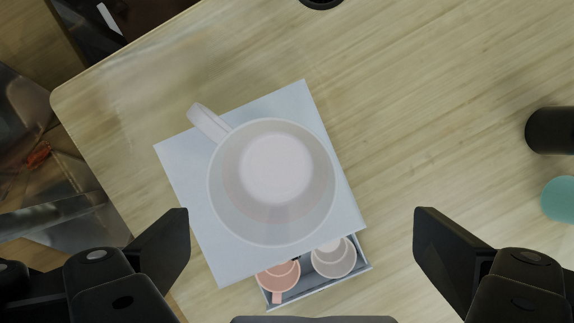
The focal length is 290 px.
What is the Euclidean distance between the white cup located at (286,165) and point (84,186) in millimeters? Reply in plain English.
Estimated: 579 millimeters.
What is the Euclidean distance between point (46,85) and point (21,160) in millimeters? Reply in plain English.
Estimated: 166 millimeters.
What is the Euclidean distance between point (1,241) and point (51,88) in millimeters? Reply in plain English.
Estimated: 342 millimeters.
What is the Euclidean distance between point (166,225) and point (86,174) in millimeters? Reply in plain English.
Estimated: 649 millimeters.
What's the camera depth reading for the white cup located at (286,165) in millimeters? Reply in plain English.
It's roughly 230 millimeters from the lens.
Depth of point (86,174) from the viewer in millimeters? Reply in plain English.
Estimated at 615 millimeters.
is point (1,241) further away than 930 millimeters from cam
(yes/no)
no
